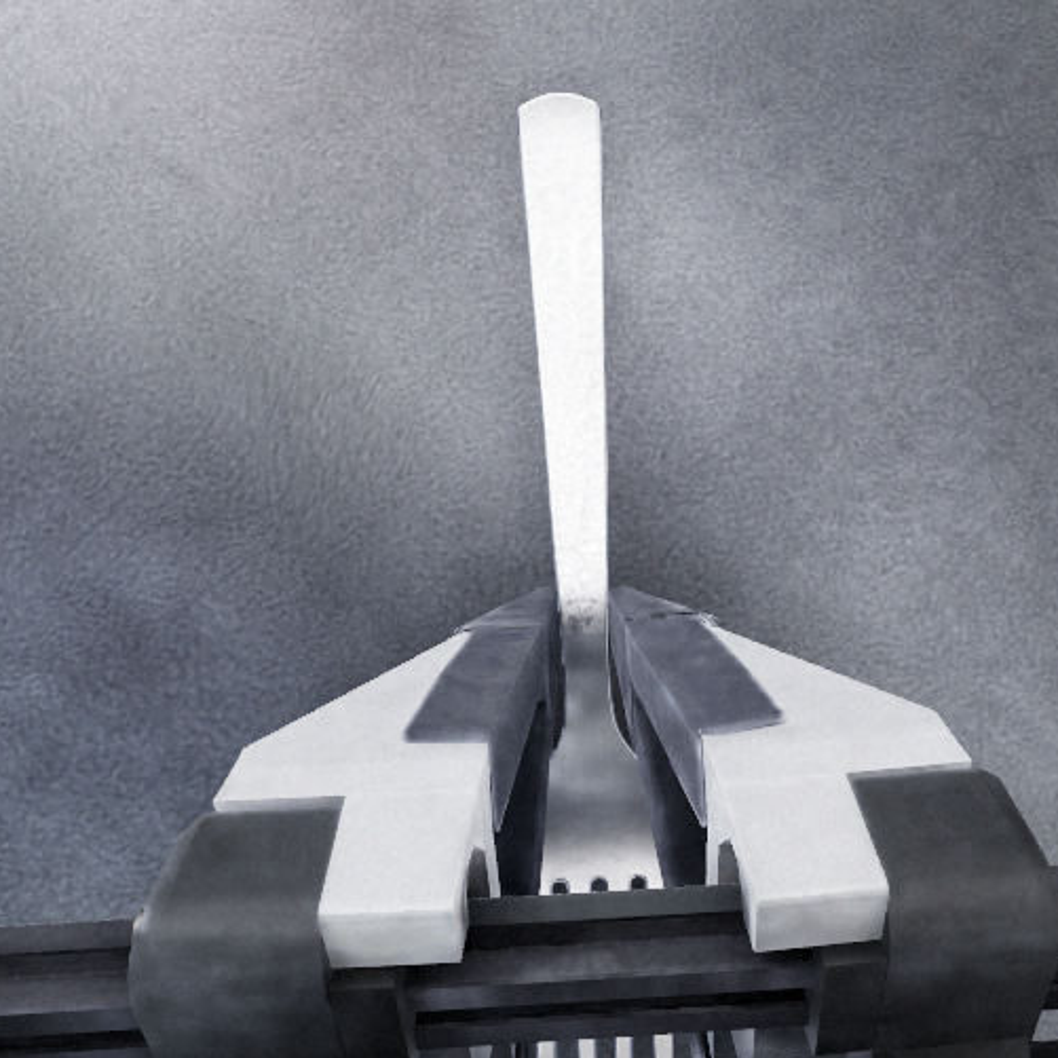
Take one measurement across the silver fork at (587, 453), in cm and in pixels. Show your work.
True size: about 14.4 cm
Edge pixels: (577, 95), (601, 880)
Apparent size = sqrt((601 - 577)^2 + (880 - 95)^2) = 785 px
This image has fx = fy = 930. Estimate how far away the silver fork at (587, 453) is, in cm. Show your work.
Distance = focal length * true size / apparent size = 930 * 14.4 / 785 = 17.1 cm
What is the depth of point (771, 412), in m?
0.197
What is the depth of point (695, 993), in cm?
8.3
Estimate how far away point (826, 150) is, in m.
0.204
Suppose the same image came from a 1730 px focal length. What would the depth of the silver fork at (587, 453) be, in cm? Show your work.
Distance = focal length * true size / apparent size = 1730 * 14.4 / 785 = 31.7 cm
